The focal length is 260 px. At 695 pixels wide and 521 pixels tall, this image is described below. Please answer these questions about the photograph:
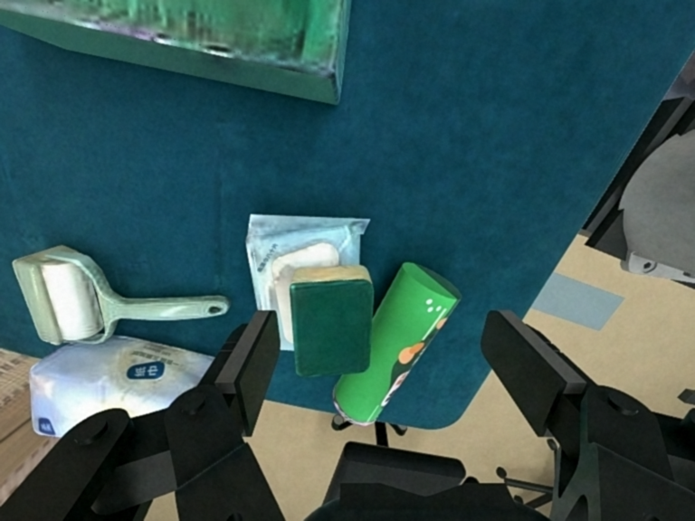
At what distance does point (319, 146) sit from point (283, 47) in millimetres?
107

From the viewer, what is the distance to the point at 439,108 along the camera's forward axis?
0.246m

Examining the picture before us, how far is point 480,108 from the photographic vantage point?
0.246 m

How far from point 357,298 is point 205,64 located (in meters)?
0.212

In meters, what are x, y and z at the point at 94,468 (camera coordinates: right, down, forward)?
(-0.048, 0.039, 0.049)

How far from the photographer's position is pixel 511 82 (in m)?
0.238

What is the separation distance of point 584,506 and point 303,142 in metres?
0.280

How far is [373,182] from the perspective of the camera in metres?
0.272

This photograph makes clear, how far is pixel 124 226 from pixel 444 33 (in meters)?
0.380

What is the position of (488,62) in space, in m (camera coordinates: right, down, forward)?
(0.128, -0.179, 0.232)

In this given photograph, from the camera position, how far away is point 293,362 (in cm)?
36.5

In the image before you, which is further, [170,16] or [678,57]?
[678,57]

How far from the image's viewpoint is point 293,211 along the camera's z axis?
283mm

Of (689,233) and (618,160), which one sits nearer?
(689,233)

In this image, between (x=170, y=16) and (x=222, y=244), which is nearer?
(x=170, y=16)

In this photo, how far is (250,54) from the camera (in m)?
0.153

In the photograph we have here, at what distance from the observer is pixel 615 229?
0.919 ft
